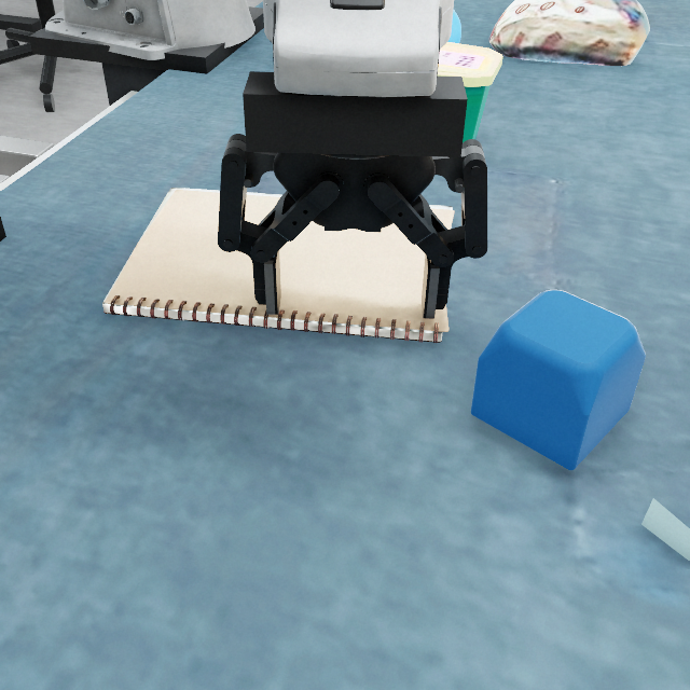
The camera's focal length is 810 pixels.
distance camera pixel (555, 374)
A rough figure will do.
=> About 0.38 metres.
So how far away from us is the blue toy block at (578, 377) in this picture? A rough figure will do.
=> About 0.37 metres.
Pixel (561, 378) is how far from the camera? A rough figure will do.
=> About 0.38 metres.
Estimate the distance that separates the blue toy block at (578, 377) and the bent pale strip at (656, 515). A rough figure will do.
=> About 0.07 metres.
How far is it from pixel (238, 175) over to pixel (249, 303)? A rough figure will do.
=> About 0.10 metres.
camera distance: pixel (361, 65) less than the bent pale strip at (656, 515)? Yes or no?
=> Yes.
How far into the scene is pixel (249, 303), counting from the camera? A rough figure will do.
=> About 0.49 metres.
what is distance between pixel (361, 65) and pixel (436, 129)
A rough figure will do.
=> About 0.04 metres.
